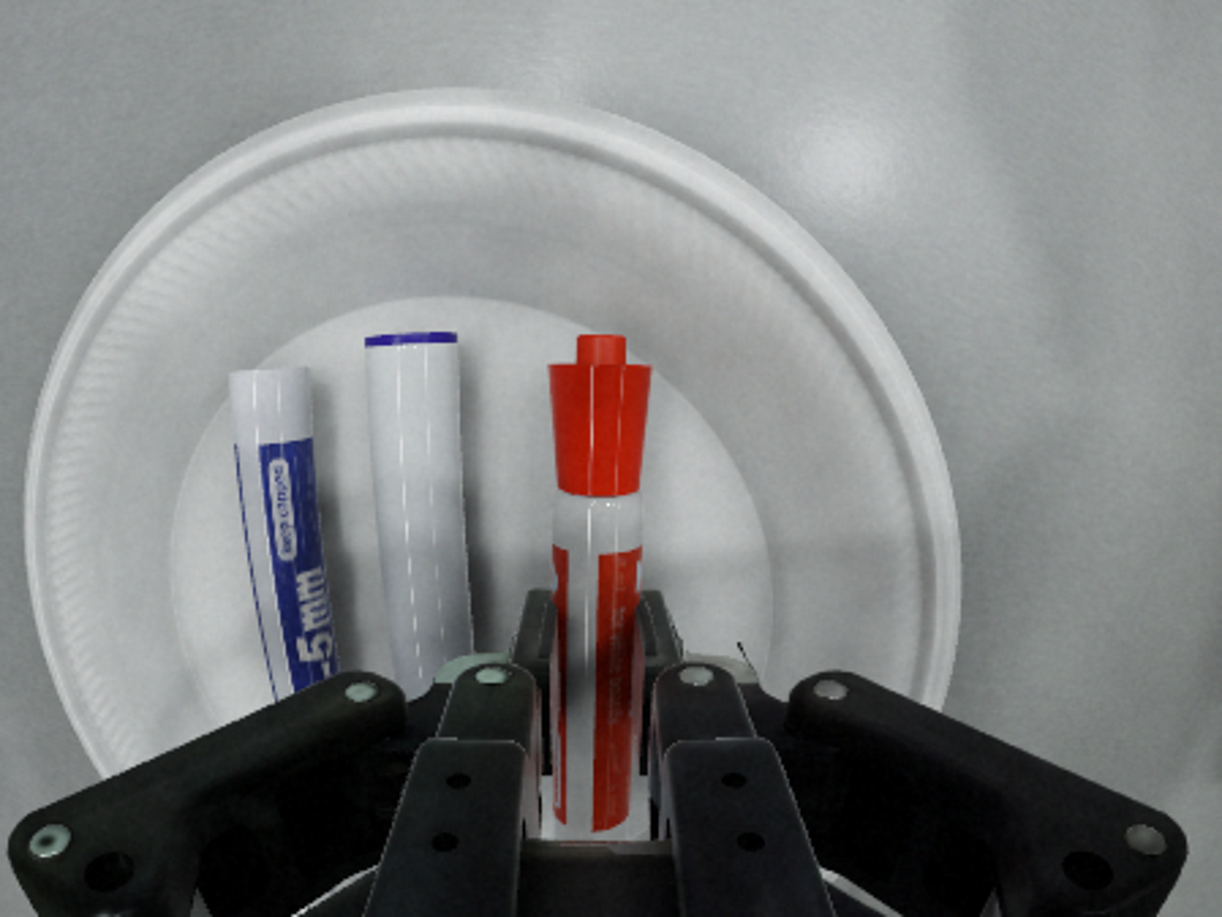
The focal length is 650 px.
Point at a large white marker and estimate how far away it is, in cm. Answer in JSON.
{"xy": [412, 360], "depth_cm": 11.5}
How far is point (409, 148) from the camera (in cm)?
10.0
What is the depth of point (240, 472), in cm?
12.2
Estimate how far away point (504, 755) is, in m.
0.064
